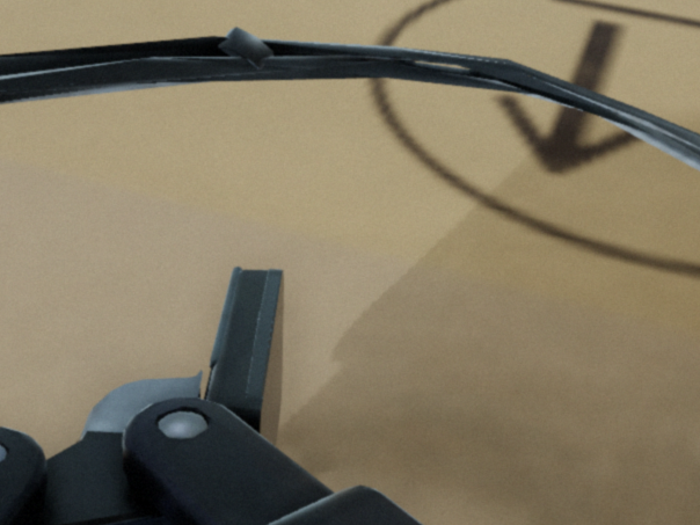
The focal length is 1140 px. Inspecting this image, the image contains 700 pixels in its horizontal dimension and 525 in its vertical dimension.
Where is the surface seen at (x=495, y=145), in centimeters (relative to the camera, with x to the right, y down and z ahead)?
(2.9, -2.3, 22.8)

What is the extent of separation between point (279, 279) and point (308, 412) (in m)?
0.028

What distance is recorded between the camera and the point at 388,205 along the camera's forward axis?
0.210 metres

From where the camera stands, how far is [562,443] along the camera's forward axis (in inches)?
6.53

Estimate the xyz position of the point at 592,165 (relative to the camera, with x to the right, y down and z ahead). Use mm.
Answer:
(48, -19, 223)

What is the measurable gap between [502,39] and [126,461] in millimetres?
177

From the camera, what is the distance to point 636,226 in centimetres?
20.8

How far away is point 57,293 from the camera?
7.36 inches

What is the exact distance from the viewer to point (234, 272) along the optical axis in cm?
15.2

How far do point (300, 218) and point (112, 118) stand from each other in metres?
0.050

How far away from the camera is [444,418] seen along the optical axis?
0.553 feet

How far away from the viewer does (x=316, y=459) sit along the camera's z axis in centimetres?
16.2

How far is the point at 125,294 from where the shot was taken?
18.7 cm

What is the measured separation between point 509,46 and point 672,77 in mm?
37

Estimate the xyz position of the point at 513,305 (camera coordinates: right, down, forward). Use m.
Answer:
(0.027, 0.007, 0.189)

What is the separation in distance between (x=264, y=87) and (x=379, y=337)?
8.1 cm

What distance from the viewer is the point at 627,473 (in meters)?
0.162

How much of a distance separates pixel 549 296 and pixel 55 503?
0.338ft
